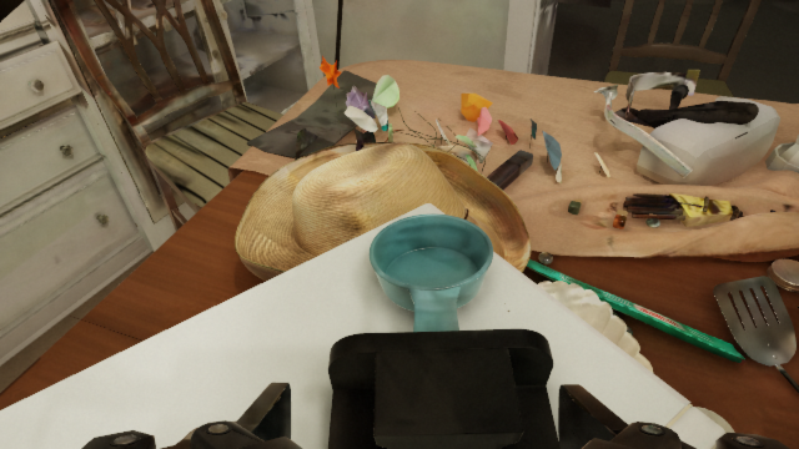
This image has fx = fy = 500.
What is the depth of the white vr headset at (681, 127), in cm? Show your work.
Real span ≈ 22.0 cm
Endpoints: (614, 127), (777, 127)
Span in the image = 777 − 614 = 163 px
Distance from the camera = focal length × real span ÷ span in the image = 500 × 22.0 ÷ 163 = 67.5 cm
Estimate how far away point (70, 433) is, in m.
0.243
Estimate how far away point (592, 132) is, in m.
0.814
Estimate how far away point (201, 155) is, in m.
1.463
